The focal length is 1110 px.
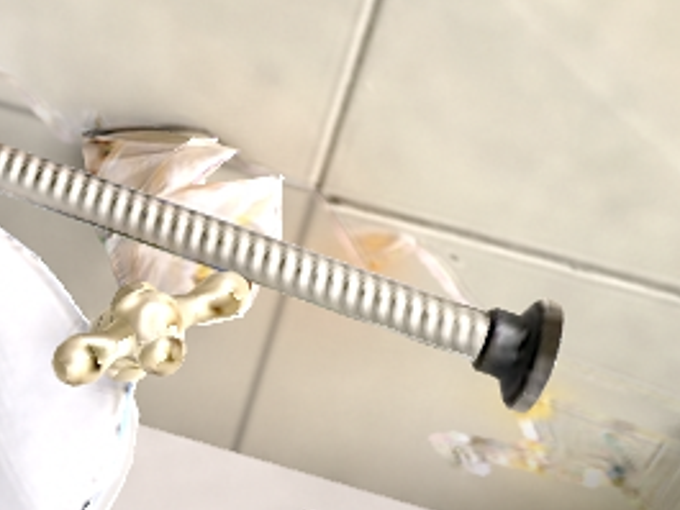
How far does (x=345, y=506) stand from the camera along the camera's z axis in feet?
2.20

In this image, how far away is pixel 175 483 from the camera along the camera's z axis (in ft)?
2.12

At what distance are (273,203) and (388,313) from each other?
0.08 metres

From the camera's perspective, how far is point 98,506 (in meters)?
0.42

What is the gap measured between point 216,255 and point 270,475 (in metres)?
0.28

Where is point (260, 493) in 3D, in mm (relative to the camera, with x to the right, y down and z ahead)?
(-47, 138, 660)

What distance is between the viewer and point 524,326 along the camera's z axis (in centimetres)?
43.5

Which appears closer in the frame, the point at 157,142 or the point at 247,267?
the point at 247,267

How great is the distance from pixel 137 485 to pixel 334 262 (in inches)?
10.44

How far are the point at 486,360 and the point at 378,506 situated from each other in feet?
0.88

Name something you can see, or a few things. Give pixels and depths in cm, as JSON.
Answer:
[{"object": "gold tap handle", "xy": [152, 334], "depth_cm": 38.0}]

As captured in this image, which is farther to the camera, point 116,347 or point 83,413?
point 83,413

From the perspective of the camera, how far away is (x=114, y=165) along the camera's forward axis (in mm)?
526

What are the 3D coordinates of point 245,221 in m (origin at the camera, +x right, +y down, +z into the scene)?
(-0.040, -0.014, 0.471)

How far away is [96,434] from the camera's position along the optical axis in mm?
420

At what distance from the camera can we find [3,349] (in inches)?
16.31

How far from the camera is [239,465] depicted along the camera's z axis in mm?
671
